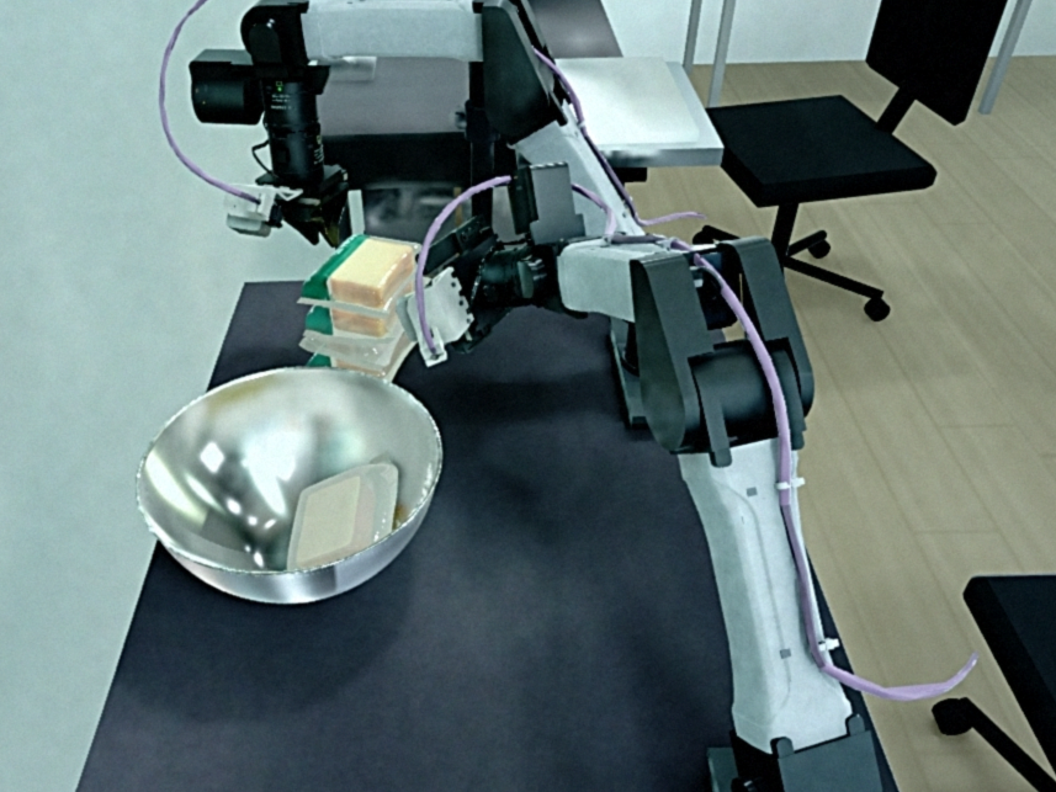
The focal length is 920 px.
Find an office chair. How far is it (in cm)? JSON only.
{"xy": [1055, 702], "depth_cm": 110.6}
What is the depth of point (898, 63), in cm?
228.3
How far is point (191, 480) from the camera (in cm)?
92.2
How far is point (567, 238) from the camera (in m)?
0.837
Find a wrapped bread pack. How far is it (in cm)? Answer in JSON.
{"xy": [377, 272], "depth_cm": 108.0}
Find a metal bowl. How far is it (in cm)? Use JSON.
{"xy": [239, 522], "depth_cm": 94.5}
